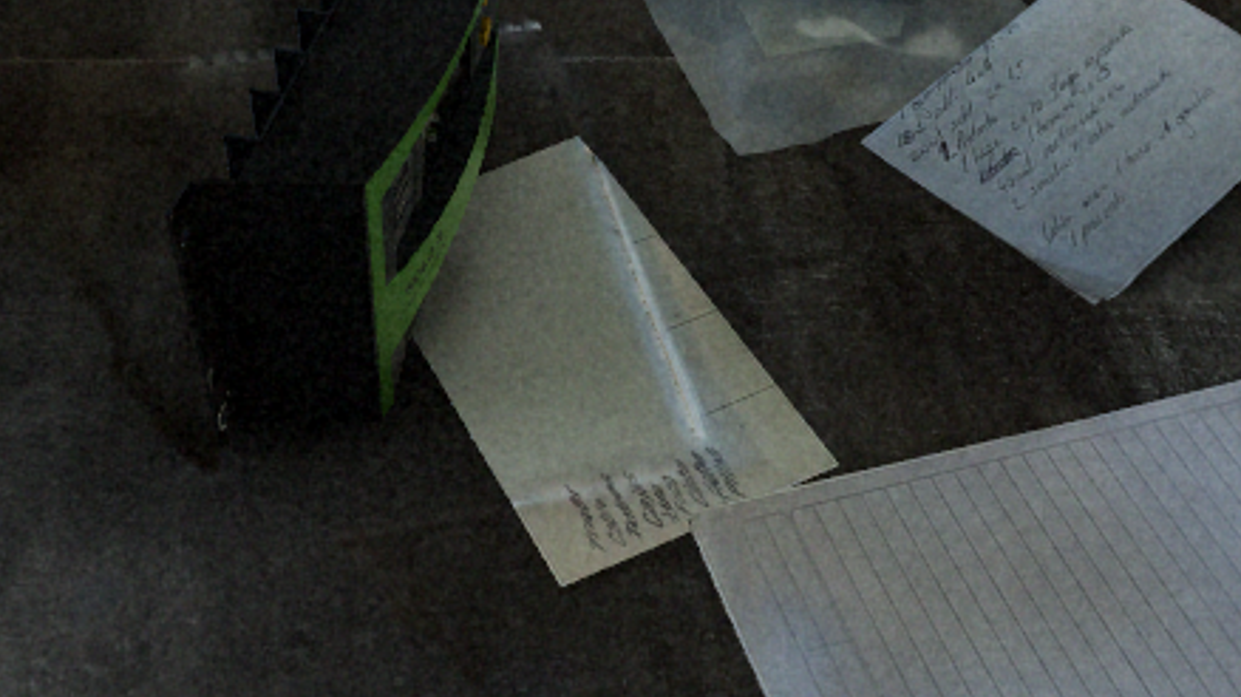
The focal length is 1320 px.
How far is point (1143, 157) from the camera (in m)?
0.50
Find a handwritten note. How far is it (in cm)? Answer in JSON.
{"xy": [1174, 123], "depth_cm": 50.5}
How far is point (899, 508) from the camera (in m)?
0.40
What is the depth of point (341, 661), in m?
0.37
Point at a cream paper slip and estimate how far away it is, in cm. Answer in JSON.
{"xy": [619, 446], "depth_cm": 41.5}
